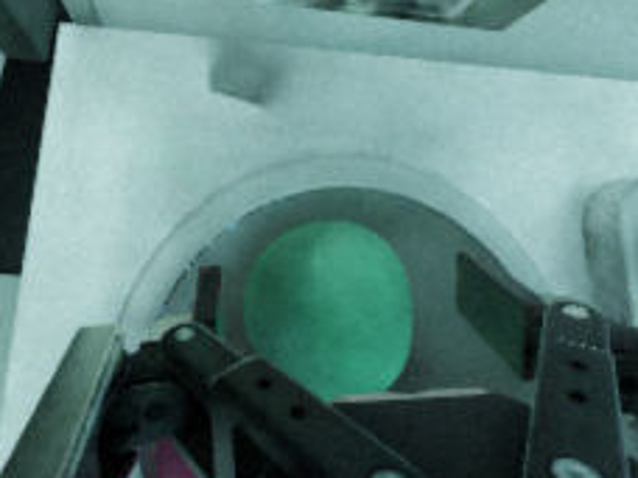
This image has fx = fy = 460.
Prompt: How far back from the lens is pixel column 253, row 476?
1) 10 cm 2) 88 cm 3) 20 cm 4) 42 cm
Response: 1)

Prompt: How far back from the lens is pixel column 303, row 43?
1) 6 cm 2) 10 cm 3) 17 cm
Response: 3)

Prompt: How far back from the lens is pixel column 404, row 102?
1) 27 cm 2) 18 cm 3) 65 cm 4) 42 cm
Response: 2)

Prompt: How far back from the lens is pixel column 4, row 177?
1) 100 cm 2) 146 cm 3) 47 cm 4) 68 cm
Response: 3)

Prompt: How far back from the lens is pixel column 113, row 294?
1) 54 cm 2) 28 cm 3) 15 cm 4) 104 cm
Response: 3)

Prompt: How far back from the lens is pixel column 423, row 384?
1) 23 cm 2) 10 cm 3) 5 cm 4) 50 cm
Response: 1)

Prompt: What is the direct line distance between pixel column 4, row 177 and pixel column 608, row 222?
1) 91 cm 2) 55 cm 3) 150 cm 4) 248 cm
Response: 2)

